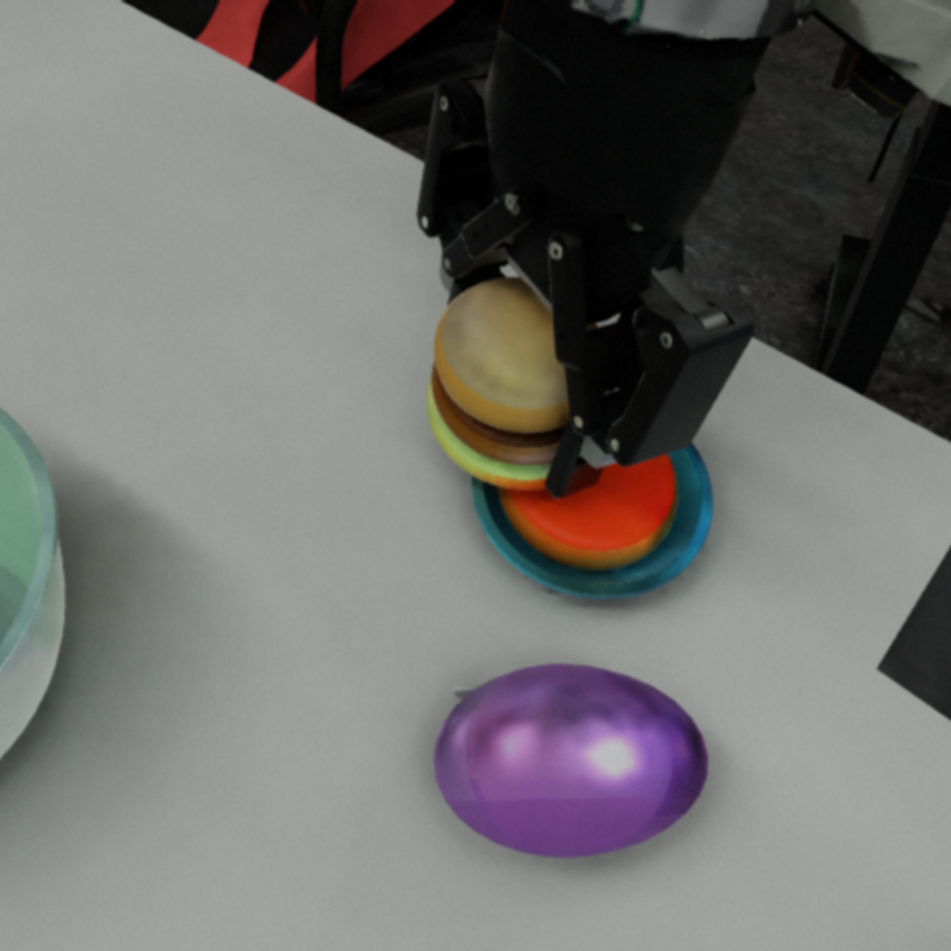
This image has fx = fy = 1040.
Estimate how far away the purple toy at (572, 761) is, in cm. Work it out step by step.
Real size: about 8.7 cm
Opposite edges: (432, 761), (708, 761)
Size in the image = 708 - 432 = 276 px
Depth = focal length * real size / size in the image = 1040 * 8.7 / 276 = 32.8 cm
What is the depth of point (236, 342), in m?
0.47
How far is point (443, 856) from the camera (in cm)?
34.4
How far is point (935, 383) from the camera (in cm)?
148.8
